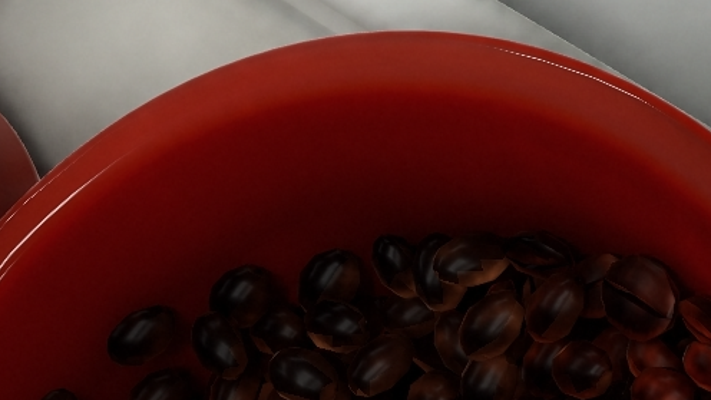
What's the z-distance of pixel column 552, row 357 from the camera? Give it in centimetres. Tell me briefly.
Relative to the camera, pixel column 552, row 357 sits at a depth of 39.3 cm.
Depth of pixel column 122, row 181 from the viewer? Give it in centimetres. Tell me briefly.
The distance between the lens and pixel column 122, row 181 is 39.7 cm.
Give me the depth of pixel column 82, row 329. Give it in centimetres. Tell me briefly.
The distance between the lens and pixel column 82, row 329 is 41.1 cm.
